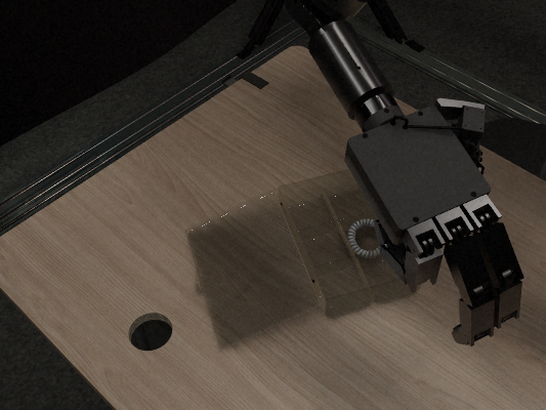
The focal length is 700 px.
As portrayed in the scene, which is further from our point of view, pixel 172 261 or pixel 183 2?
pixel 183 2

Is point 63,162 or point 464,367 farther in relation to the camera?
point 63,162

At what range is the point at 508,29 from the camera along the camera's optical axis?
2.21 m

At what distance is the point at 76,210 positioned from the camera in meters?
0.93

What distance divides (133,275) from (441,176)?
0.41 meters

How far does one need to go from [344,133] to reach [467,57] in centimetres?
125.6

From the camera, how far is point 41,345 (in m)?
1.51

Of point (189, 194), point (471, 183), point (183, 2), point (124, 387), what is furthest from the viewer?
point (183, 2)

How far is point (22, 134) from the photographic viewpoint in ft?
6.39

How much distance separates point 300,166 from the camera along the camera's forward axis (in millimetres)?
975

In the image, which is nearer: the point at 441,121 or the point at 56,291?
the point at 441,121

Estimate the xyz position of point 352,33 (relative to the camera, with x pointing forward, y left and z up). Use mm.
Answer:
(693, -79, 169)

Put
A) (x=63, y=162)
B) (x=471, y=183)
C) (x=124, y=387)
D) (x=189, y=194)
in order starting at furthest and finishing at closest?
(x=63, y=162) > (x=189, y=194) > (x=124, y=387) > (x=471, y=183)

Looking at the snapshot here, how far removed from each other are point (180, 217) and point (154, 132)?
1.05 meters

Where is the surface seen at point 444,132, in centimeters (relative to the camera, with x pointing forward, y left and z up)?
(64.7, -15.8, 6.7)

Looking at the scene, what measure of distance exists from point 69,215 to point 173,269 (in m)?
0.17

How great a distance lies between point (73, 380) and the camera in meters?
1.46

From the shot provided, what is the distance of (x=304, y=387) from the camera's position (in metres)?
0.76

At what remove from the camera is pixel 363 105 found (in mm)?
662

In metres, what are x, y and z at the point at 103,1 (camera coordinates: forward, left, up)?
(1.935, 0.460, 0.554)

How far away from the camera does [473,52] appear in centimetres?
213.7

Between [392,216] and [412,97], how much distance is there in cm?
146.5

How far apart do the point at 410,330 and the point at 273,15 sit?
4.932ft
